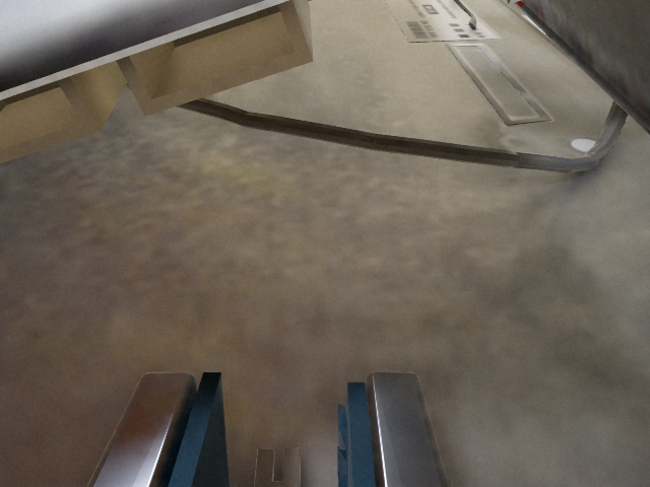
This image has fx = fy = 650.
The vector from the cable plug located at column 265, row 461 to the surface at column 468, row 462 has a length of 3 cm.
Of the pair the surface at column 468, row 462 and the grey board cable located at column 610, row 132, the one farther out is the grey board cable located at column 610, row 132.
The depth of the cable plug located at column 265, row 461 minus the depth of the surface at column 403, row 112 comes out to -11 cm.
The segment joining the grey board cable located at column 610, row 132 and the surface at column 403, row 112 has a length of 6 cm.
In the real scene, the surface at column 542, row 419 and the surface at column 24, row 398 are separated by 8 cm, point to point.
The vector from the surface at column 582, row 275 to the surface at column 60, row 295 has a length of 11 cm.
